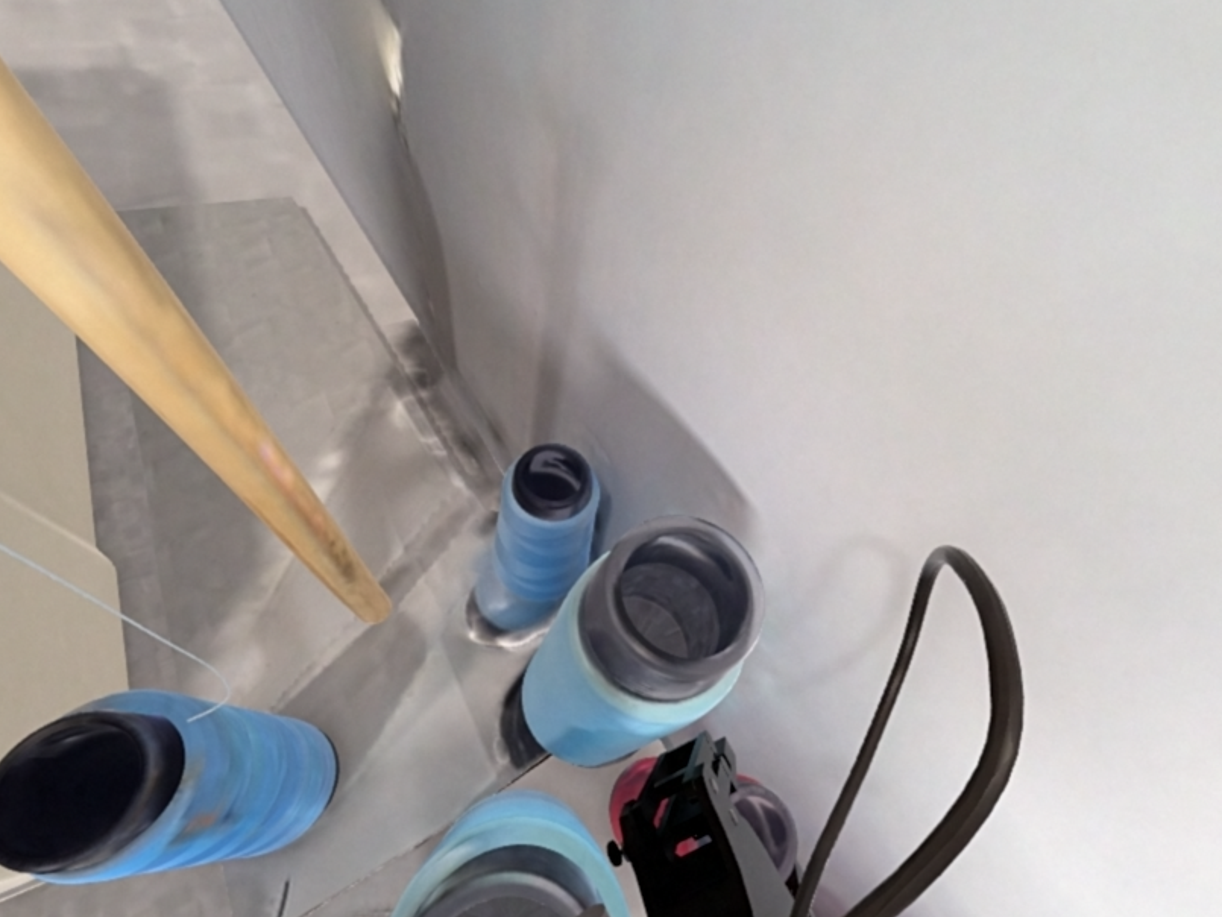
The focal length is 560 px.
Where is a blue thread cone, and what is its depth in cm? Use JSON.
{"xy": [41, 803], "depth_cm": 13.7}
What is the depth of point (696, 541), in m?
0.17
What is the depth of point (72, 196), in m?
0.08
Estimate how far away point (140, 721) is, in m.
0.14
